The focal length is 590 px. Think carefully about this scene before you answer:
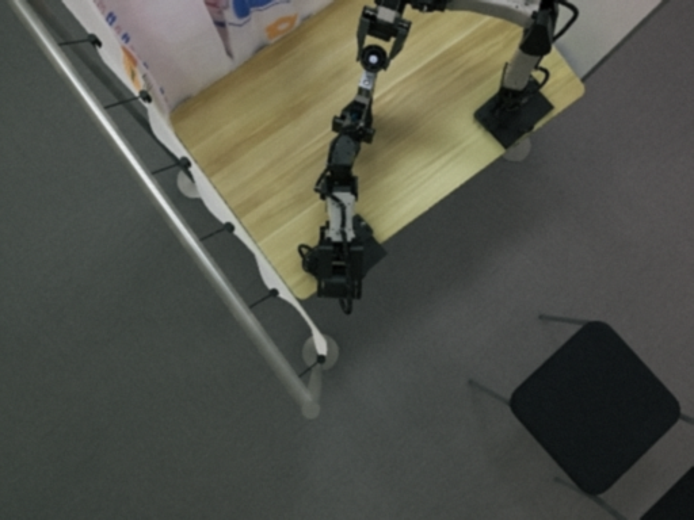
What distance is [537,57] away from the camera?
132.5cm

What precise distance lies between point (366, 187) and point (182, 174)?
3.341 feet

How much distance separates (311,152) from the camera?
1620 mm

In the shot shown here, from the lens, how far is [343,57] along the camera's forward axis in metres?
1.653

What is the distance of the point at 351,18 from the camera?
1.667 metres

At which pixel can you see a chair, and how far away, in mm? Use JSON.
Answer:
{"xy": [607, 427], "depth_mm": 1840}

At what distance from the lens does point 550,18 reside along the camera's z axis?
1.241m

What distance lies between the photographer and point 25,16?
0.755 m

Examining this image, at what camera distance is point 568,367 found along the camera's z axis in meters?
1.855

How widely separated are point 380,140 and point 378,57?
0.408 metres

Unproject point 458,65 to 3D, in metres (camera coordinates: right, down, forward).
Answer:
(0.313, -0.544, 1.663)

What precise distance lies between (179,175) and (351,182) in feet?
3.897

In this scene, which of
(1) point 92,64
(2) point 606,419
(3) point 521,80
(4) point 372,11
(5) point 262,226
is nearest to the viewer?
(4) point 372,11

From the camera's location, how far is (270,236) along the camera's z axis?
1.590 meters

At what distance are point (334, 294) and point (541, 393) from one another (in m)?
0.958

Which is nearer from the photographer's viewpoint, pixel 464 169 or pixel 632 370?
pixel 464 169

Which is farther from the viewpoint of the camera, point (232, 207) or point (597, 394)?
point (597, 394)

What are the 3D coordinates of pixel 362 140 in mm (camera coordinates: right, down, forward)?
(38, -289, 1432)
